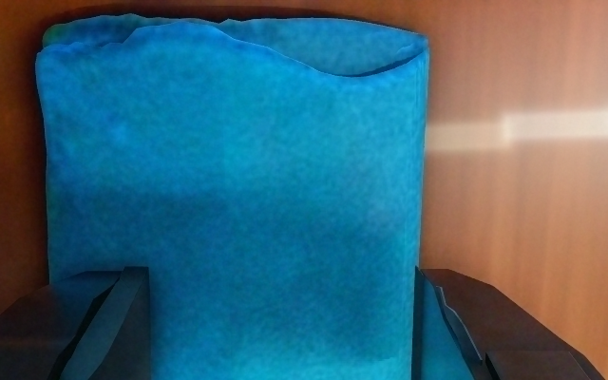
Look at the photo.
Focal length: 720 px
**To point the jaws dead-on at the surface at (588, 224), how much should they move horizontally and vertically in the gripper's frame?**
right: 0.062 meters; up: 0.013 meters

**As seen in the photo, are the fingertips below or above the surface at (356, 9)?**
below

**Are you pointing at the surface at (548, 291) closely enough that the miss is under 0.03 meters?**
no

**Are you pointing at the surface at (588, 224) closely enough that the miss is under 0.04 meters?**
no

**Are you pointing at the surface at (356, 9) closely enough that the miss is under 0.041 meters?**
no

